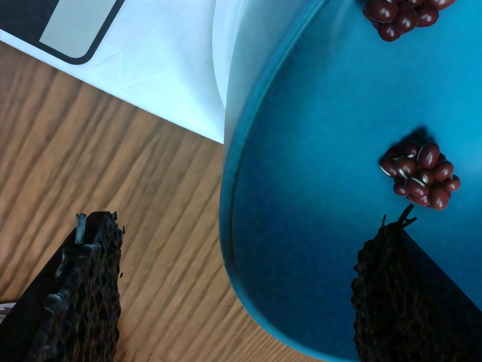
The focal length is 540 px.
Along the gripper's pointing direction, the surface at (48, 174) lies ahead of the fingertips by 95 millimeters.
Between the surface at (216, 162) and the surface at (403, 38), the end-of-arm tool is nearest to the surface at (403, 38).
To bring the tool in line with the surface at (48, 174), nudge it left.
